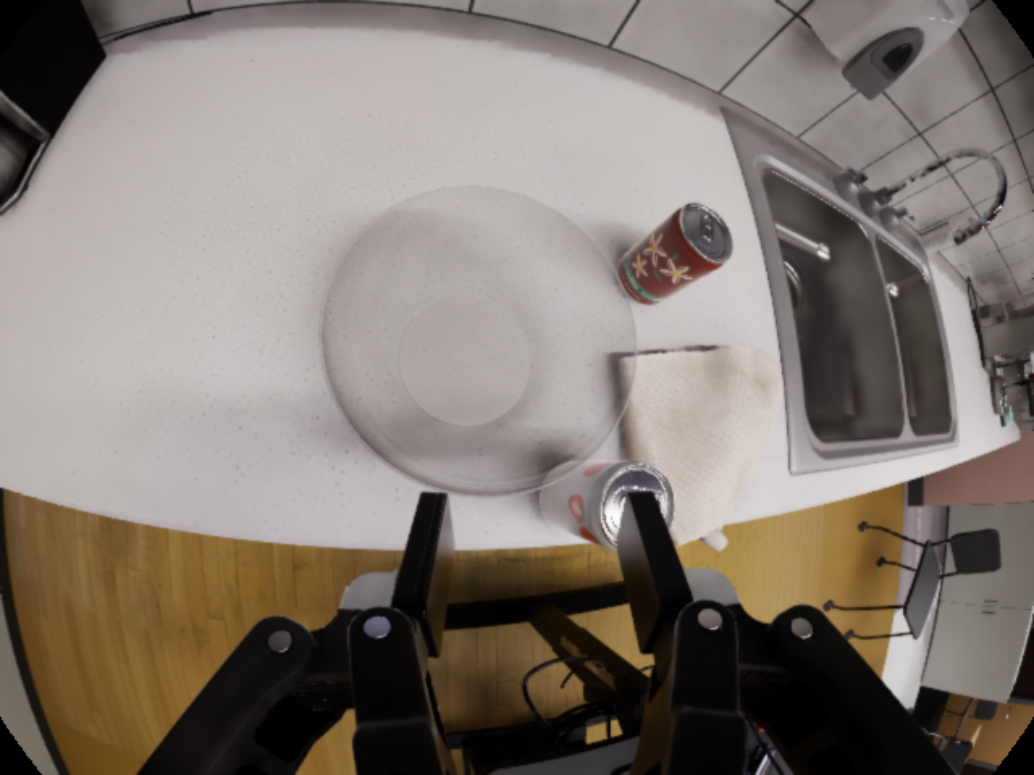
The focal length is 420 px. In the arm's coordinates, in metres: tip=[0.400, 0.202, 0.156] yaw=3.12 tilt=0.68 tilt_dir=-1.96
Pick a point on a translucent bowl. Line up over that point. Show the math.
Translucent bowl: pixel (433, 328)
Spot straight below the gripper: (458, 483)
Error right in the image: about -0.013 m
Error up in the image: about 0.115 m
Image right, in the arm's axes = (cos(yaw), sin(yaw)) = (cos(3.12), sin(3.12)) = (-1.000, 0.022)
Image up, in the arm's axes = (-sin(yaw), cos(yaw)) = (-0.022, -1.000)
Move = error right * image right + error up * image up = -0.013 * (-1.000, 0.022) + 0.115 * (-0.022, -1.000) = (0.010, -0.115) m
Goal = tip + move = (0.400, 0.202) + (0.010, -0.115) = (0.410, 0.087) m
Length of the move = sqrt(0.010^2 + (-0.115)^2) = 0.115 m
Lined up before moving (within 0.02 m)? 0.115 >= 0.02, so no
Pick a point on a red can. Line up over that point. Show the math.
Red can: pixel (698, 244)
Spot straight below the gripper: (458, 483)
Error right in the image: about 0.167 m
Error up in the image: about 0.172 m
Image right, in the arm's axes = (cos(yaw), sin(yaw)) = (cos(3.12), sin(3.12)) = (-1.000, 0.022)
Image up, in the arm's axes = (-sin(yaw), cos(yaw)) = (-0.022, -1.000)
Move = error right * image right + error up * image up = 0.167 * (-1.000, 0.022) + 0.172 * (-0.022, -1.000) = (-0.171, -0.168) m
Goal = tip + move = (0.400, 0.202) + (-0.171, -0.168) = (0.229, 0.034) m
Length of the move = sqrt((-0.171)^2 + (-0.168)^2) = 0.240 m
Lined up before moving (within 0.02 m)? 0.240 >= 0.02, so no
